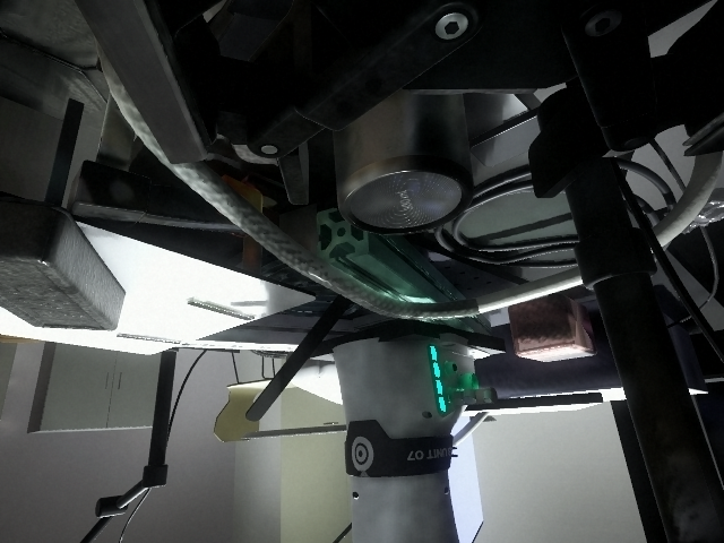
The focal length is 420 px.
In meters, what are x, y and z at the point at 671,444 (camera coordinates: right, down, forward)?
(0.115, 0.064, 0.156)

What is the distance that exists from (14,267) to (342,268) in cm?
17.3

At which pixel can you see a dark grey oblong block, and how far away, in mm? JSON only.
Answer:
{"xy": [49, 273], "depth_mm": 191}

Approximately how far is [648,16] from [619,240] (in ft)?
0.393

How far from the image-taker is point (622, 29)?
0.071m

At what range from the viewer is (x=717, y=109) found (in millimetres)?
103

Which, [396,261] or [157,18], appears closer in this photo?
[157,18]

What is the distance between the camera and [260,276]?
0.914 feet

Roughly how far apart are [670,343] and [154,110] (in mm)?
194

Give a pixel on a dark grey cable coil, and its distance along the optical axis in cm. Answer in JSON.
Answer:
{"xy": [503, 180], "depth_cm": 27.8}

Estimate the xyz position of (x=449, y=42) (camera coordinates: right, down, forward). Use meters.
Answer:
(0.015, -0.039, 0.072)

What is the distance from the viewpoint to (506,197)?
31.0 centimetres

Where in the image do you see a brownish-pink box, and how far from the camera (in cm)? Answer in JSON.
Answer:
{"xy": [551, 327], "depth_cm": 50.5}

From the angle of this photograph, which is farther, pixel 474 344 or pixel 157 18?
pixel 474 344

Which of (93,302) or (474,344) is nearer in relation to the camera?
(93,302)

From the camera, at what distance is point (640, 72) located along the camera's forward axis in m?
0.081

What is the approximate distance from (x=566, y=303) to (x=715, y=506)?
14.99 inches

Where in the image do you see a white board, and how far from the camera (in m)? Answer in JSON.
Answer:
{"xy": [152, 272], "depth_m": 0.264}

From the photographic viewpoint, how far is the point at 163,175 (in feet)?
0.864

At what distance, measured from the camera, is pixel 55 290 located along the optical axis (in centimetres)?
21.5

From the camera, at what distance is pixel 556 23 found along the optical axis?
0.251ft
